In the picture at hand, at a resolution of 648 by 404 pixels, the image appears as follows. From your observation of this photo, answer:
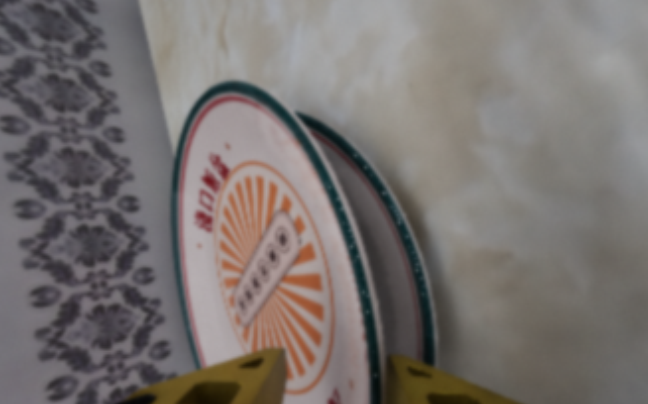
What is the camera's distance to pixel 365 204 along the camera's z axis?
0.122 meters

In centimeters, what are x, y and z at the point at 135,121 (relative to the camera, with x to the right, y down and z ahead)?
(-16.3, -6.7, 27.8)

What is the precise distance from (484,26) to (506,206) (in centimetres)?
6.3

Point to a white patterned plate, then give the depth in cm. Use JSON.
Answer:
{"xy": [290, 222], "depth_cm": 13.5}

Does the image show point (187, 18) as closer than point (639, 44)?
No

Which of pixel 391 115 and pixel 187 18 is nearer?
pixel 391 115

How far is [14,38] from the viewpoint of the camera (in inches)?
9.50

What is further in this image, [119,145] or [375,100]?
[119,145]

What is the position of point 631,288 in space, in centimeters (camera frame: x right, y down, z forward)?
(9.0, 2.6, 7.9)

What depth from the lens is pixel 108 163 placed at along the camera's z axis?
0.826 feet

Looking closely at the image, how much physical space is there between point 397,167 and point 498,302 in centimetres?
6.7

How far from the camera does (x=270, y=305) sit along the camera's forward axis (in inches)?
6.09

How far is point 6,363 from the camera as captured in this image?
0.178m

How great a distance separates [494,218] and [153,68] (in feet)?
1.078

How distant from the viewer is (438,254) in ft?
0.387

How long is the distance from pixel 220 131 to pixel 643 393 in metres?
0.193

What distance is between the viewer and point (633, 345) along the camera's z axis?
78 mm

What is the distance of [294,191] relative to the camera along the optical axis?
12.9cm
